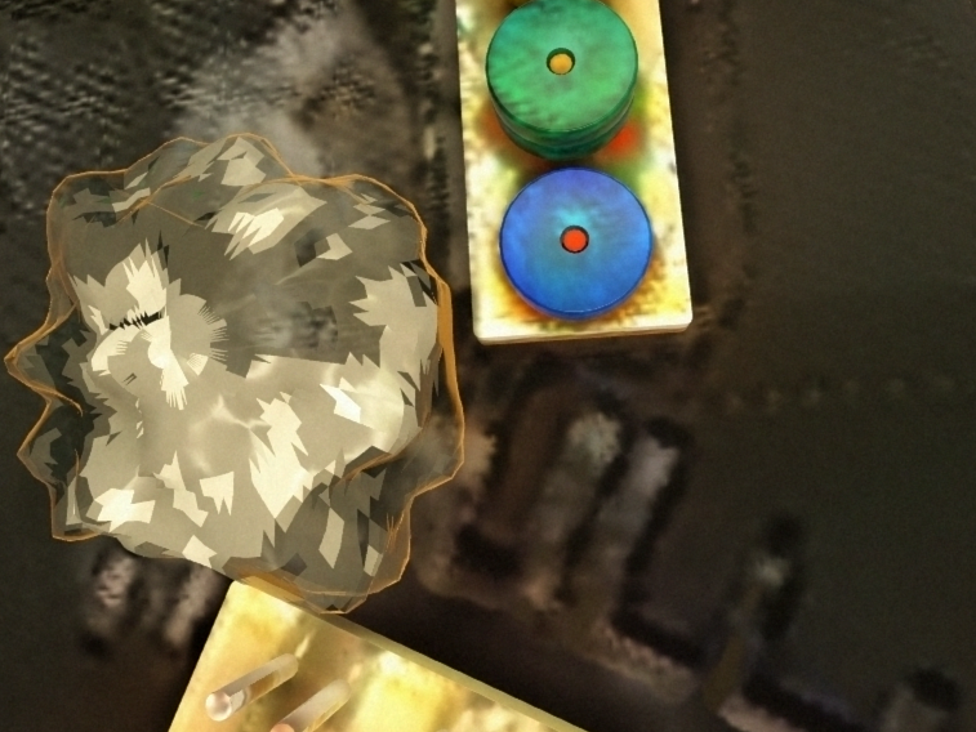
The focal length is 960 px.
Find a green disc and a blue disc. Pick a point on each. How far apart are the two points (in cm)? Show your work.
Green disc: pixel (613, 49), depth ≈ 22.6 cm
Blue disc: pixel (543, 262), depth ≈ 22.8 cm
Offset in the image plane ≈ 5.3 cm
Depth offset = 22.8 - 22.6 = 0.2 cm
Distance = √(offset in the image plane² + depth offset²) = √(5.3² + 0.2²) = 5.3 cm
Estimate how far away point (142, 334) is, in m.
0.215
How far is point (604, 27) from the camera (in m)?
0.228
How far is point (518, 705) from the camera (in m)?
0.222
